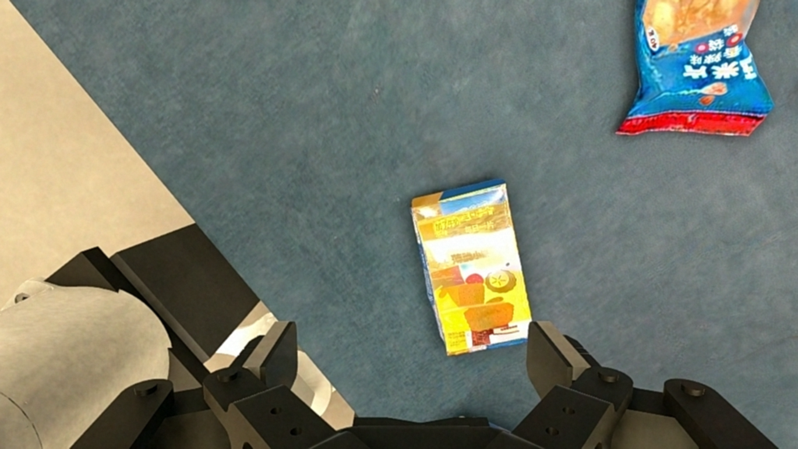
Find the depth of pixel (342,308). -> 43.7 cm.
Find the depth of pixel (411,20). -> 39.2 cm.
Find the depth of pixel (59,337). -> 34.0 cm.
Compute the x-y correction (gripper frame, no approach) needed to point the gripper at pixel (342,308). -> 6.2 cm to the left, 8.4 cm down.
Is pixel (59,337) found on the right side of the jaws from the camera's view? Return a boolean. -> False
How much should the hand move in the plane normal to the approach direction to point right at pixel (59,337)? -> 27.1 cm to the left, 7.3 cm down.
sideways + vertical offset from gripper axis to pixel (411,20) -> 0.7 cm to the right, 18.8 cm up.
